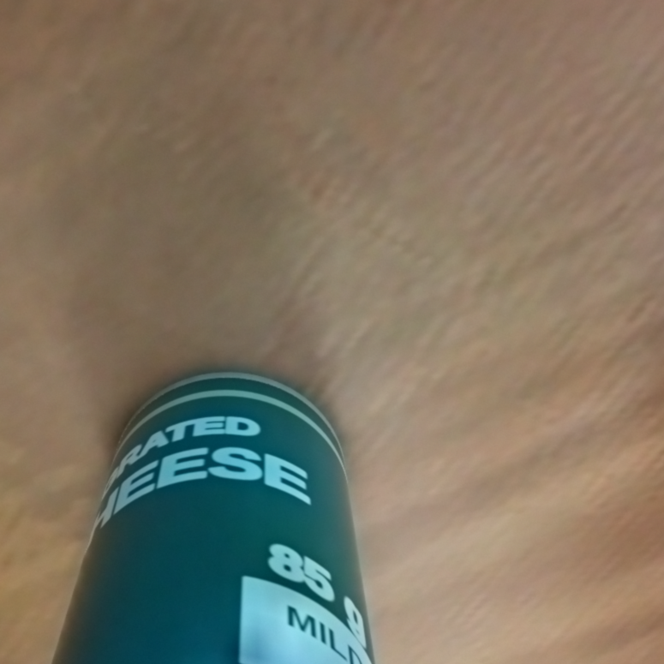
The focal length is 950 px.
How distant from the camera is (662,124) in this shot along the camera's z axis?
0.146m

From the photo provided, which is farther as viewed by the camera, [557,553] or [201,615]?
[557,553]

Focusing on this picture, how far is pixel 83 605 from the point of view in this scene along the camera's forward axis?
10.7 cm

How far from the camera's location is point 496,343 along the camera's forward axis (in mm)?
157

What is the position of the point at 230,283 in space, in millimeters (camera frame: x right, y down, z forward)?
(-16, -8, 150)

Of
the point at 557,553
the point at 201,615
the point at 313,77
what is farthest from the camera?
the point at 557,553

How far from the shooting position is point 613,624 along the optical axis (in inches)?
7.04

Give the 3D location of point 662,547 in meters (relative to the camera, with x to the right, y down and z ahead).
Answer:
(0.059, 0.039, 0.173)

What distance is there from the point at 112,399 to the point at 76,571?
36 mm

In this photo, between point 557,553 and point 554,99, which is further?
point 557,553

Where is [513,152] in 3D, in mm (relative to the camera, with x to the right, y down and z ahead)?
(27, -27, 146)

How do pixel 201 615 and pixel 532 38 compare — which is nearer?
pixel 201 615

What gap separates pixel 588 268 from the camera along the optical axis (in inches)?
6.03

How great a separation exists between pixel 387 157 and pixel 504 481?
0.197 feet

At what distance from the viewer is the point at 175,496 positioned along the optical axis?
0.119 metres

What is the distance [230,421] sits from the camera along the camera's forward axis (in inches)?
5.43

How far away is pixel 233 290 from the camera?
15.1cm

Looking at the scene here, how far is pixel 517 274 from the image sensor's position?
153mm

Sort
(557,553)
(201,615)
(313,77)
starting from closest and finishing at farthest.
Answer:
(201,615)
(313,77)
(557,553)

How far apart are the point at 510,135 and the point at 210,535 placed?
75 mm

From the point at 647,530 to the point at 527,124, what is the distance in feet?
0.250

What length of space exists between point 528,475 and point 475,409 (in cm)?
1.6
